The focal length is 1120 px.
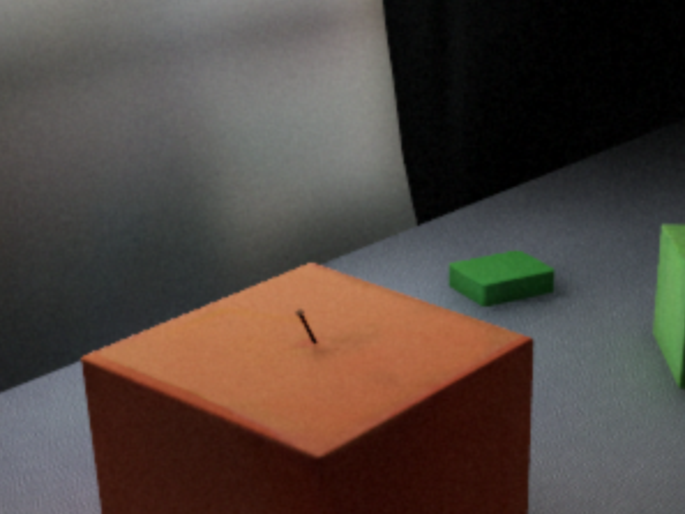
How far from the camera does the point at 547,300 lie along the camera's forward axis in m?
0.617

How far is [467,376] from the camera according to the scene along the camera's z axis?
0.338 metres

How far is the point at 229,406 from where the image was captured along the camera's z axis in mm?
327

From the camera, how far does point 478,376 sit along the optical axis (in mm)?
342

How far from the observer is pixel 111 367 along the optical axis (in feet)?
1.157

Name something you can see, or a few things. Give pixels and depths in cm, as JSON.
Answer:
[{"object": "orange cube block", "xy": [289, 452], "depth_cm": 30.7}]

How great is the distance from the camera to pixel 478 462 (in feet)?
1.163

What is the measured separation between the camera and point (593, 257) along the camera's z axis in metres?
0.674

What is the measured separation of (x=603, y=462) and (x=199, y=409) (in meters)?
0.209

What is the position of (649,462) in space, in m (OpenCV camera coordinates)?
(0.130, 0.087, 0.464)

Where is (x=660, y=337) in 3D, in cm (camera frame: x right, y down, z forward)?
(16.1, 4.1, 55.3)

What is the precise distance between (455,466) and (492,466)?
21mm

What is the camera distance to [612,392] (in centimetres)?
51.9
